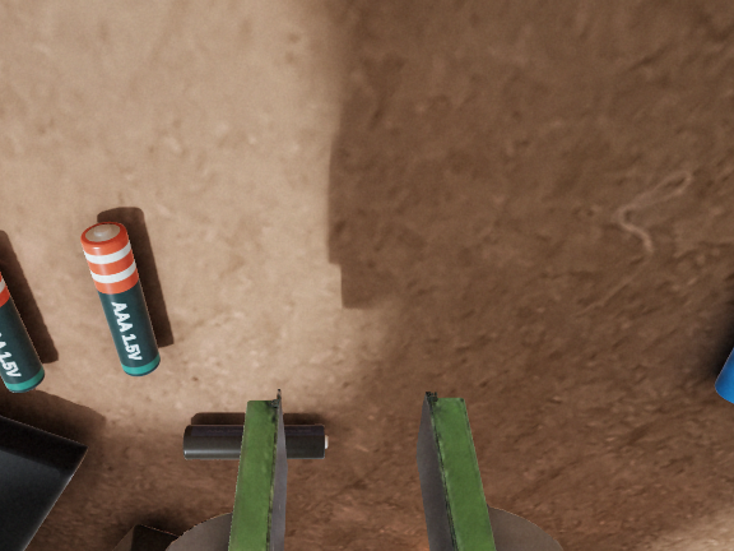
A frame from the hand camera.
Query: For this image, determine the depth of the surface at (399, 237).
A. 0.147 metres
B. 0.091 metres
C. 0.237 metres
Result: A. 0.147 metres
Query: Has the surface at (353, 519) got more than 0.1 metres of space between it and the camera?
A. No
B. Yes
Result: B. Yes
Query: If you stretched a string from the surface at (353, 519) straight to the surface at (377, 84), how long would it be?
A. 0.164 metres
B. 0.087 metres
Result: A. 0.164 metres
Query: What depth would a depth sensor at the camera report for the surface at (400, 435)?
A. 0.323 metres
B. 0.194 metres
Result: B. 0.194 metres
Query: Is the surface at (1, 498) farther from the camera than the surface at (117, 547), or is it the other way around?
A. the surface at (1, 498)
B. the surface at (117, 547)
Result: B. the surface at (117, 547)
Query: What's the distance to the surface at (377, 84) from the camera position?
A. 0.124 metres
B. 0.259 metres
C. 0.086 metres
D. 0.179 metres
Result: A. 0.124 metres
